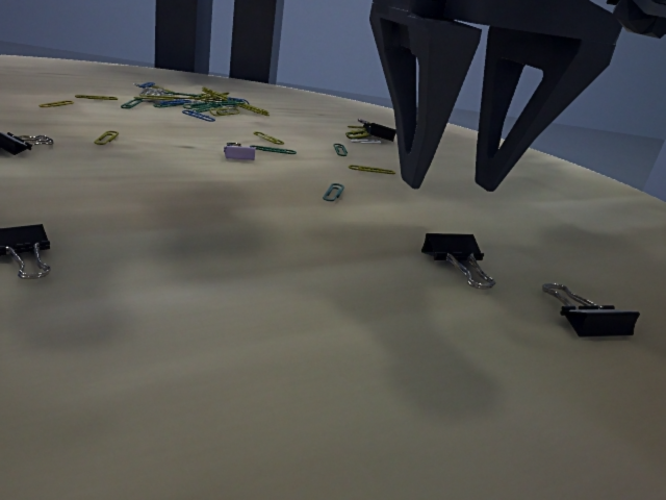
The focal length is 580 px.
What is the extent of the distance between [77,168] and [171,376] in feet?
0.647

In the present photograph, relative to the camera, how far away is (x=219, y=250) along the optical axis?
0.251 metres

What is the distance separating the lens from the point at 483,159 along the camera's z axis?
0.281 m

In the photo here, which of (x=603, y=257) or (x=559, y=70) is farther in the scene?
(x=603, y=257)

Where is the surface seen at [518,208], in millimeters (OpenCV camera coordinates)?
(120, -27, 372)

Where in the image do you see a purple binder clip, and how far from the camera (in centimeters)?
[250,154], 38.1 centimeters

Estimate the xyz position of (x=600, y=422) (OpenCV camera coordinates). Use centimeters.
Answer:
(8.3, 5.3, 17.9)

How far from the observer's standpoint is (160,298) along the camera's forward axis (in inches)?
8.18

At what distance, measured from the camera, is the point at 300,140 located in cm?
45.5

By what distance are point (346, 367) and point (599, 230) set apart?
9.37 inches

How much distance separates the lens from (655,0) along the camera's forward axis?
153mm

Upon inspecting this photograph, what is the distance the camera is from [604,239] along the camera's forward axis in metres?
0.341

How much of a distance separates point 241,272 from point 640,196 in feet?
1.160

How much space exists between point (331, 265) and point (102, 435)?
0.130m

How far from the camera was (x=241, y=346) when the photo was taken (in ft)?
0.617

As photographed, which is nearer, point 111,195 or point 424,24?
point 424,24

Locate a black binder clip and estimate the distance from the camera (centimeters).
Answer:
(376, 129), 48.3 centimeters

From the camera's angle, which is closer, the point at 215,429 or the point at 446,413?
the point at 215,429

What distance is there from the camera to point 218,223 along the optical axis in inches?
10.96
